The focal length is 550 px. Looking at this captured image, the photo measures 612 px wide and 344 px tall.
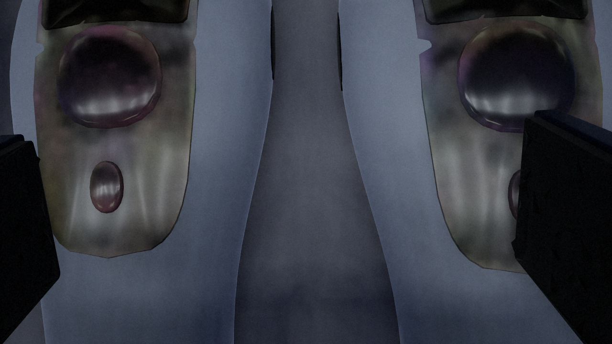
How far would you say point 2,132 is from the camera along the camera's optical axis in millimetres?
189

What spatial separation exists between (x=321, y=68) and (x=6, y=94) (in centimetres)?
11.0

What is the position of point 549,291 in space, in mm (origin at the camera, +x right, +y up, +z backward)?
(36, -18, -81)

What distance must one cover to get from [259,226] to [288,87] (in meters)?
0.046

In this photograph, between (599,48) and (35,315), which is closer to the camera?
(599,48)

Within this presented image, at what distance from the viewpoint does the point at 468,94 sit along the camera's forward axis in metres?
0.114

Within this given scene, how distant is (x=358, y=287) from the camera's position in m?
0.167

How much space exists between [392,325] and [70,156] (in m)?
0.101

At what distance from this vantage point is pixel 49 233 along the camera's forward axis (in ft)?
0.309

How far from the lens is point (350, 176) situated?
17.3 cm

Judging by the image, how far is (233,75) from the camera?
0.433ft

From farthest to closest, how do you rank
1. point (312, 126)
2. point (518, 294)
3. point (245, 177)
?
point (312, 126), point (245, 177), point (518, 294)

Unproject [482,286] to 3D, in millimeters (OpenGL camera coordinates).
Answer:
(37, -24, -114)

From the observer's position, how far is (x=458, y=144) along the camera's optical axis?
4.54 inches

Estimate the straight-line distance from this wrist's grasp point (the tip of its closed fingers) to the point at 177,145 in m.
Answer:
0.042

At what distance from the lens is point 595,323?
68mm

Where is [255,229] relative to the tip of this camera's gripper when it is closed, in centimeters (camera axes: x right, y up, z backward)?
(-1.2, -1.3, -8.0)

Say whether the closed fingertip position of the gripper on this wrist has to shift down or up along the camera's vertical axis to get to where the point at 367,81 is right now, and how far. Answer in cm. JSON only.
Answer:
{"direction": "up", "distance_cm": 2.5}

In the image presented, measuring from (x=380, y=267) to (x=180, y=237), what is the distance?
0.068 m

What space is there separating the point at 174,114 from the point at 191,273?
0.037 metres

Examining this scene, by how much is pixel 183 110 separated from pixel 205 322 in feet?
0.164

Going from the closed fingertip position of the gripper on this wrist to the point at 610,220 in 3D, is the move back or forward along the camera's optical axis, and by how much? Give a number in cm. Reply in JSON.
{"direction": "back", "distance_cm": 3.0}

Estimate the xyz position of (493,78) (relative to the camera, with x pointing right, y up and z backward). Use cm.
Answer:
(3.9, 1.9, -11.3)

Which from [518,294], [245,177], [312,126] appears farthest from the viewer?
[312,126]

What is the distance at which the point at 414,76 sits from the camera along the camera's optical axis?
11.9 cm

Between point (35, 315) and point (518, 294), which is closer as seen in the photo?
point (518, 294)
